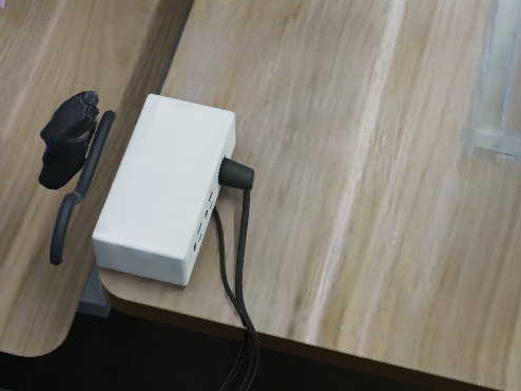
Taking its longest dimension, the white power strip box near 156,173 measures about 14.3 cm.
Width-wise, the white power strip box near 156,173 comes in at 7.9 cm.
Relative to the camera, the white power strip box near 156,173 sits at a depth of 98.4 cm.
